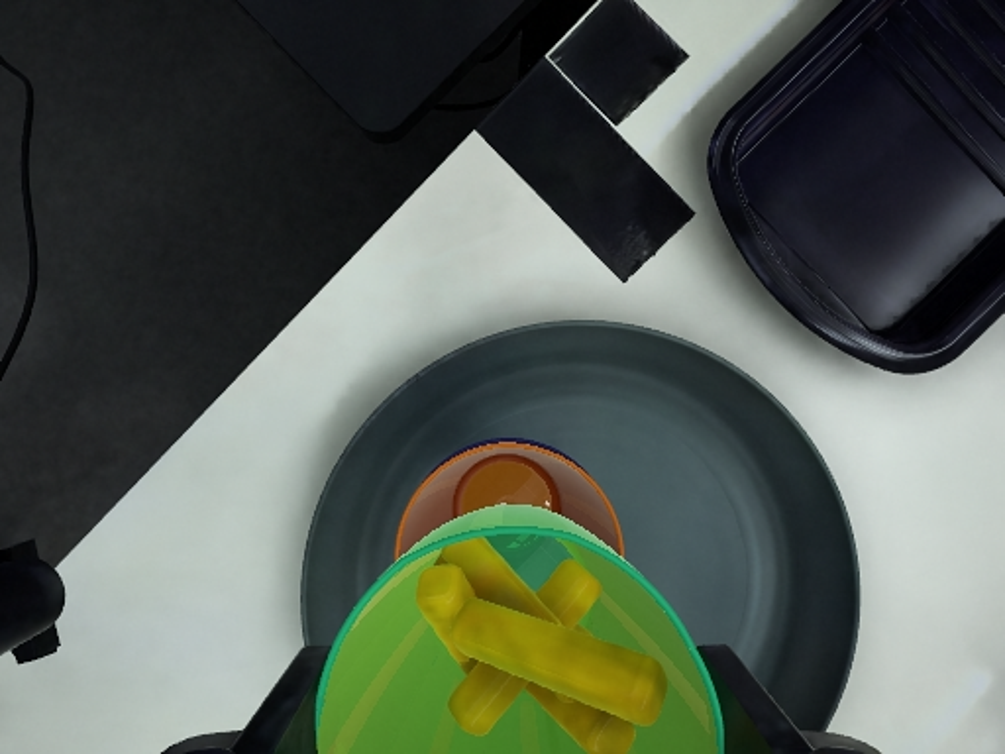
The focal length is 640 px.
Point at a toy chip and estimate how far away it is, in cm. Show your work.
Position in the image: (578, 672)
Edges: (455, 614), (665, 698)
Span in pixels = sqrt((665 - 455)^2 + (698 - 614)^2) = 226 px
Actual span ≈ 5.0 cm
Depth = focal length * actual span / span in pixels = 640 * 5.0 / 226 = 14.2 cm
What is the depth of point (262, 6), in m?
0.354
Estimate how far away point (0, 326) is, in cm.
109.0
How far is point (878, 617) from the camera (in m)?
0.323
